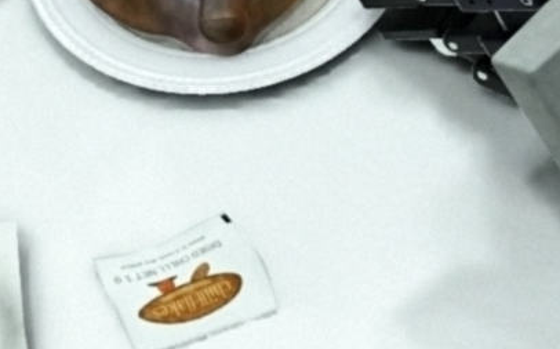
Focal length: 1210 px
Prompt: What's the distance from my viewpoint to the spot at pixel (302, 54) (centimeters)? Just the number.
Response: 55.3

Prompt: Give an estimate of the distance between the spot at pixel (552, 208) and the spot at pixel (181, 174). In centimeters, please. Just the number.
Response: 16.2

Prompt: distance camera the spot at pixel (464, 326)
In centimeters, please. Just the number.
Response: 49.1

Prompt: How far is the spot at pixel (22, 97) from where the picture was taken (centimeters)? Just the number.
Response: 56.4

Prompt: Estimate the distance between the camera and the spot at pixel (469, 208). In centimeters, please. Just the number.
Response: 51.9

Prompt: Can you estimate how far the spot at pixel (371, 13) is from the spot at pixel (22, 97) (centimeters)? Just the number.
Response: 16.7

Prompt: Estimate the camera's range to the spot at pixel (181, 174). In centimeters, please. Just the number.
Response: 53.7

Prompt: Give the depth of the spot at pixel (552, 208) relative to the camera. In centimeters, please. Just the number.
Response: 51.7

